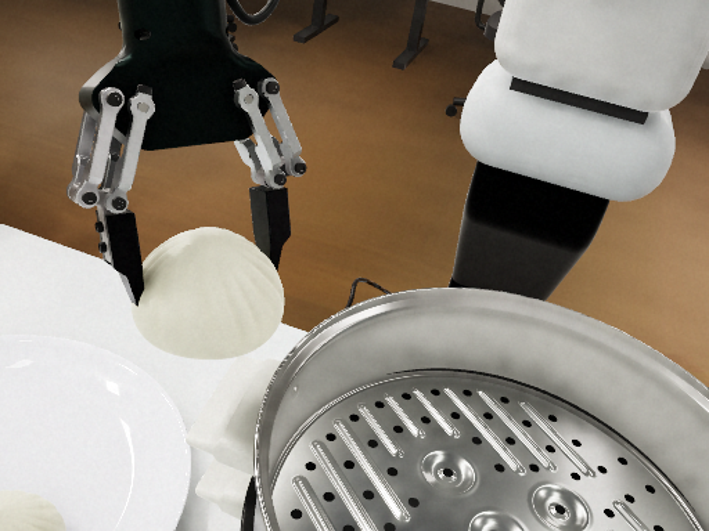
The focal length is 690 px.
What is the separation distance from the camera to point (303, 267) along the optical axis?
7.009ft

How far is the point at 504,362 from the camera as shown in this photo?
51.3 centimetres

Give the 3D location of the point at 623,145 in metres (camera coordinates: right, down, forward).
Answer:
(0.299, -0.133, 0.766)

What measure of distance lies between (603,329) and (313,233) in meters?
1.866

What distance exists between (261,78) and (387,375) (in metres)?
0.245

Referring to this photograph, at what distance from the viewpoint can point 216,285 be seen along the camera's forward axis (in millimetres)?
330

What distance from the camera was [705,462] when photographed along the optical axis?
435 mm

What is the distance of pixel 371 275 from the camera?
84.96 inches

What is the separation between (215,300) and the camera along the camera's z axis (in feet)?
1.081

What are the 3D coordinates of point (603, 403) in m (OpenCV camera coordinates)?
(0.178, 0.098, 0.492)

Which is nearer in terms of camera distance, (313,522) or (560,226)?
(313,522)

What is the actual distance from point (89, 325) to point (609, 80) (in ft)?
1.964

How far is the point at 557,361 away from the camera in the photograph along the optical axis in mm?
499

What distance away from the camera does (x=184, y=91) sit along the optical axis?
12.75 inches

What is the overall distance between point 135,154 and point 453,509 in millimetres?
275

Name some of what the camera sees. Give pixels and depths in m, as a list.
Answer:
- white steamed baozi (180, 300): 0.328 m
- silver steamer (321, 369): 0.445 m

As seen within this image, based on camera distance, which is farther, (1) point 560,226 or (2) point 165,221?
(2) point 165,221

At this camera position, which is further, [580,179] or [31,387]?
[580,179]
